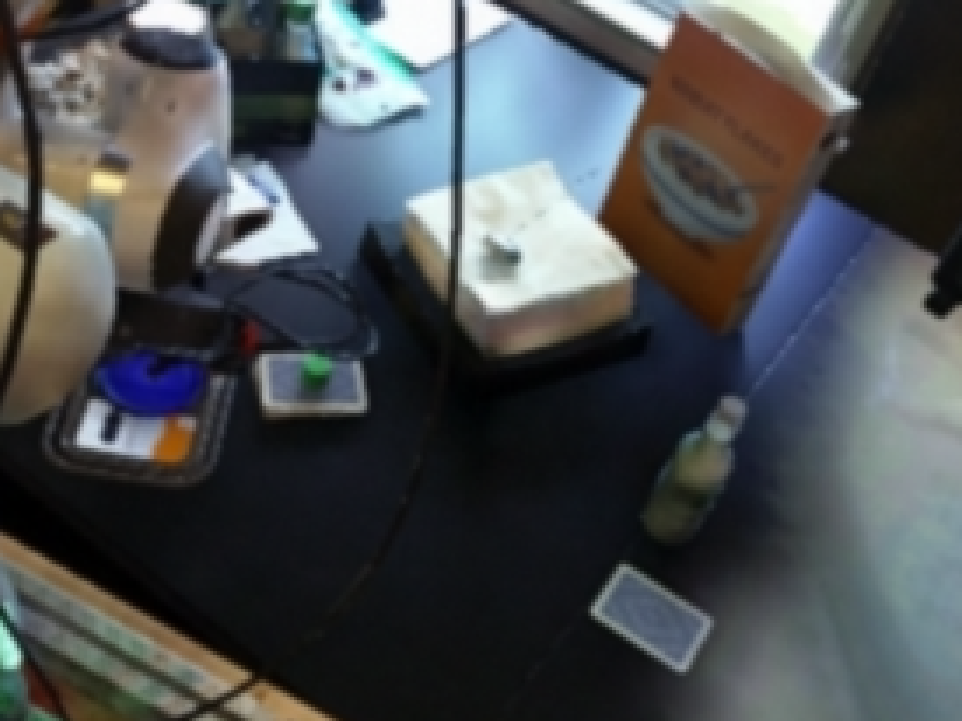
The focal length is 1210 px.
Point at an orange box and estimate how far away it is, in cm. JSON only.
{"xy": [743, 169], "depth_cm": 117.3}
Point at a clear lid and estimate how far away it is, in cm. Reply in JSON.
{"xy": [141, 449], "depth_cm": 99.7}
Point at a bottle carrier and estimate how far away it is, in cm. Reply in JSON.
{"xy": [285, 99], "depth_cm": 128.3}
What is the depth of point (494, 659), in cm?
94.1
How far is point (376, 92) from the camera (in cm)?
141.9
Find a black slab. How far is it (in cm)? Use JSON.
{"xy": [554, 362], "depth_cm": 114.7}
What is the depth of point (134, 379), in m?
1.038
